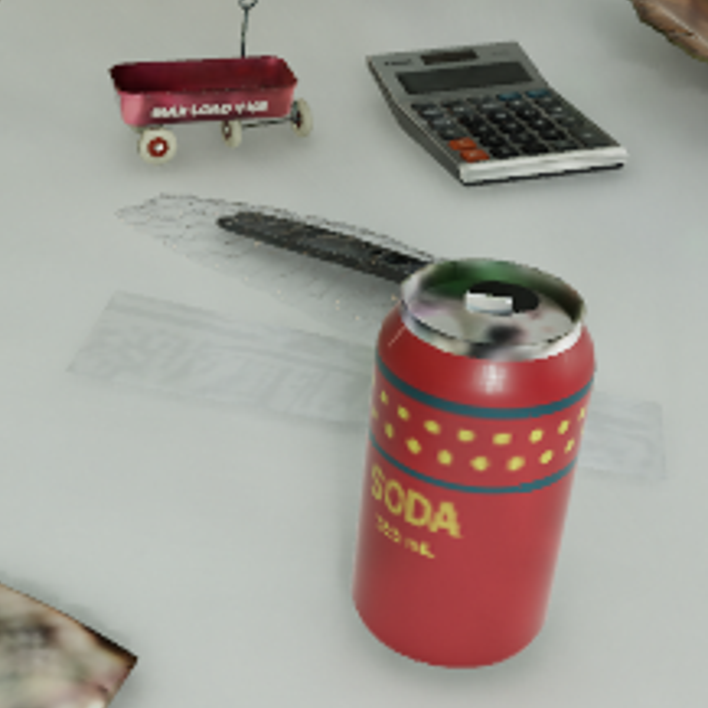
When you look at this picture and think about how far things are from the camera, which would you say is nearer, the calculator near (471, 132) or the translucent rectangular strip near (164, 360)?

the translucent rectangular strip

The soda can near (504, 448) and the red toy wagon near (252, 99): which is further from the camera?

the red toy wagon

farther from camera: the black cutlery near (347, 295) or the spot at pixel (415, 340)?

the black cutlery near (347, 295)

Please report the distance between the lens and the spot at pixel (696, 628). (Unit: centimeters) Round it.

52 cm

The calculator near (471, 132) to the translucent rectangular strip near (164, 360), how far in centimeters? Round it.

28 cm

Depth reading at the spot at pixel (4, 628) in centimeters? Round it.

47 cm

